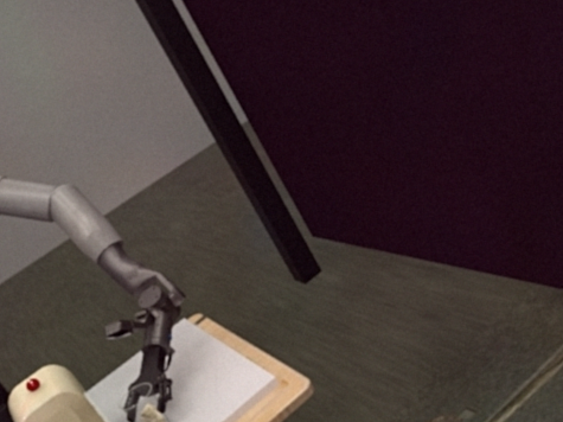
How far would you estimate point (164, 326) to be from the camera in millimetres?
1534

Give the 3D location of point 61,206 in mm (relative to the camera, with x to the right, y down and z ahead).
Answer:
(-490, -9, 1647)

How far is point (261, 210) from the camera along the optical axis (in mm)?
3148

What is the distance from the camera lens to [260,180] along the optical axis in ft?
10.179

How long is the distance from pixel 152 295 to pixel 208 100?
1521mm

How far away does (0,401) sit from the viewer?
5.818ft

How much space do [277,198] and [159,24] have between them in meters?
0.863

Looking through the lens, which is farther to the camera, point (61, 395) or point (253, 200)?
point (253, 200)

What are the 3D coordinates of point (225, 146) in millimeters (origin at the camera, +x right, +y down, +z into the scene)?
(-230, -267, 3033)

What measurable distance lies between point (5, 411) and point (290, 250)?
6.105 feet

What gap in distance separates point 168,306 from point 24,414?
1.283 feet

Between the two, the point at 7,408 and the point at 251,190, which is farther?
the point at 251,190

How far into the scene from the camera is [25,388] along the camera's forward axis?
4.510 feet

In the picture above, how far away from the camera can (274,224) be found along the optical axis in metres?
3.155

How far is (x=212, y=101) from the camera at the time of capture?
296.8 centimetres

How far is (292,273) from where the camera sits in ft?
10.881

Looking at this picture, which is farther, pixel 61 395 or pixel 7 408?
pixel 7 408
